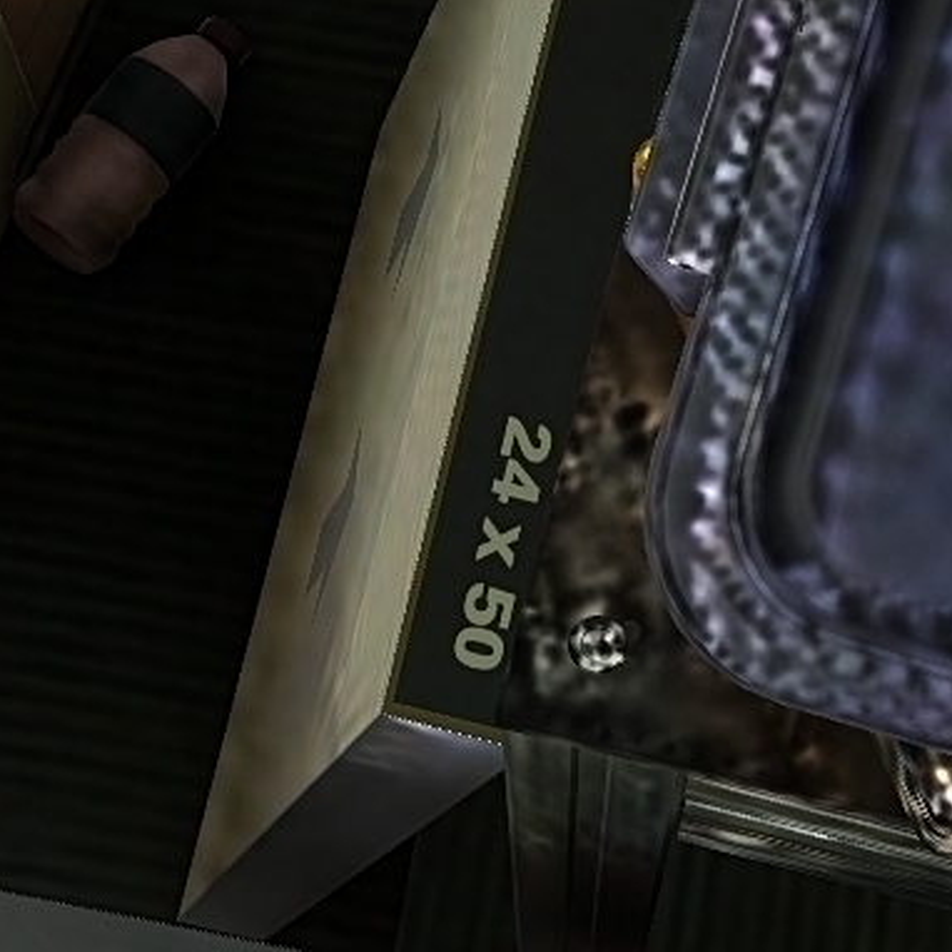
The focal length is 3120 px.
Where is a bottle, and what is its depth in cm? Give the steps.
Position in the image: (76, 193)
Edges: (42, 251), (228, 23)
Apparent span = √((228 − 42)² + (251 − 23)²) = 294 px
True span ≈ 14.9 cm
Depth = focal length × true span / apparent span = 3120 × 14.9 / 294 = 158.1 cm
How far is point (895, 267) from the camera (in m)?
0.654
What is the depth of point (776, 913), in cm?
148.9
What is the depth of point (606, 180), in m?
0.917
